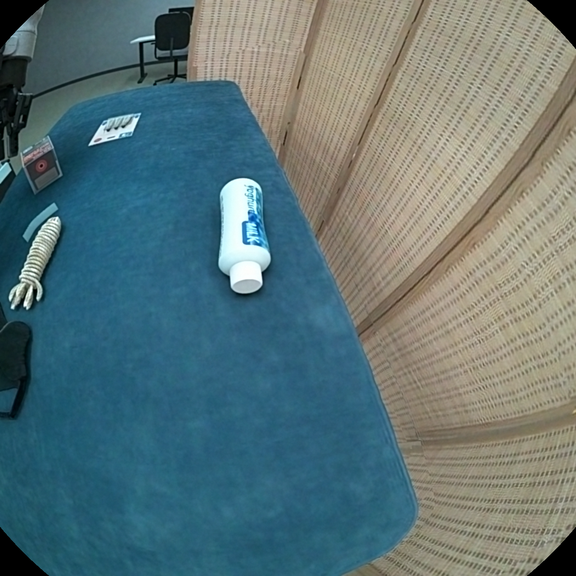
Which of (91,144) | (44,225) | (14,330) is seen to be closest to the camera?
(14,330)

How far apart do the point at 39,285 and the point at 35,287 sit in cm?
1.3

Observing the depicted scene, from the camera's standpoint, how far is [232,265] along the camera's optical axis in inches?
12.12

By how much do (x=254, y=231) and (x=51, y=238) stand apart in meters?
0.34

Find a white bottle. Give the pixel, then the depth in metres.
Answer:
(243,204), 0.337 metres

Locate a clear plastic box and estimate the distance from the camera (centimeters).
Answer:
[33, 158], 30.3 centimeters

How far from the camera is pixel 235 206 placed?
336 mm

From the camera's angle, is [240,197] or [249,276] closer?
[249,276]

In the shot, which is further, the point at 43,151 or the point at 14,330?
the point at 43,151

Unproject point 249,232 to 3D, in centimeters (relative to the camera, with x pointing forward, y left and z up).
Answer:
(31.0, 4.7, 6.8)

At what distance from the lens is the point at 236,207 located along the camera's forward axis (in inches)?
13.19

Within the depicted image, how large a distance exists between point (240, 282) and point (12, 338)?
1.095ft

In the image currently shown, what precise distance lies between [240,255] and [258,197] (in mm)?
114

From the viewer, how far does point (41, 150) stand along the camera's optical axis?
12.54 inches

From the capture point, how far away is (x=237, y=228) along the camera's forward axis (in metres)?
0.31

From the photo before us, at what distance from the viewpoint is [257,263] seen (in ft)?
1.02

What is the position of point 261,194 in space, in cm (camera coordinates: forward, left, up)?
(37.3, 4.1, 14.2)

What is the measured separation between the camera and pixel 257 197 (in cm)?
35.5

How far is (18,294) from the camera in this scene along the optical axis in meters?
0.23
